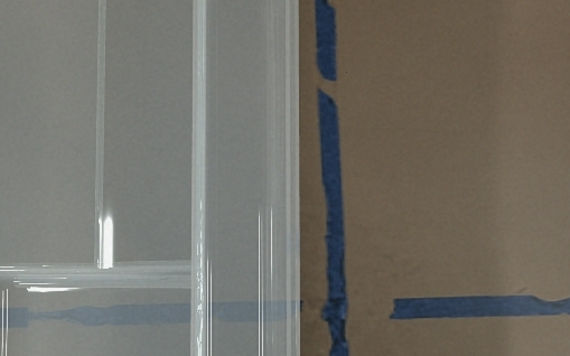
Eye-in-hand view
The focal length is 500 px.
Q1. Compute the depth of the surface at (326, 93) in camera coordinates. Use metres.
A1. Roughly 0.27 m.

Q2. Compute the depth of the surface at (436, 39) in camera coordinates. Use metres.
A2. Roughly 0.27 m.

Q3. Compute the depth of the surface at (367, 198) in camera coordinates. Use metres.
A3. Roughly 0.26 m.

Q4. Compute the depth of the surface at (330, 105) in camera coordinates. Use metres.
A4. Roughly 0.27 m.

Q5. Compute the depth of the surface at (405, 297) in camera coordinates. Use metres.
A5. Roughly 0.26 m.

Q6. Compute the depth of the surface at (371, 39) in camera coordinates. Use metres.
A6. Roughly 0.27 m.

